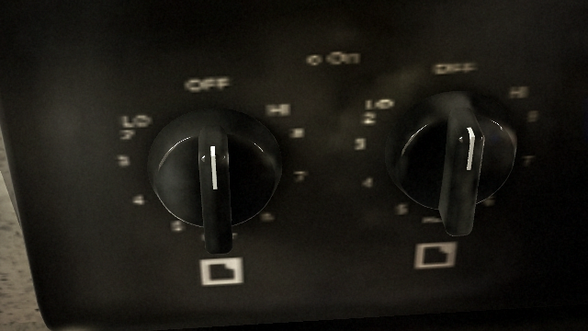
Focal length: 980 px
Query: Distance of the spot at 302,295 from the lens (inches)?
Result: About 14.5 inches.
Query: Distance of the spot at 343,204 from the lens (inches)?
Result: About 13.6 inches.
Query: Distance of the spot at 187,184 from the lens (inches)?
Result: About 12.6 inches.
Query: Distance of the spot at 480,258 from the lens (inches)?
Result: About 14.4 inches.
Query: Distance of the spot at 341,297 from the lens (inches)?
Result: About 14.6 inches.
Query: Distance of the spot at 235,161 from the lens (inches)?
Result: About 12.4 inches.
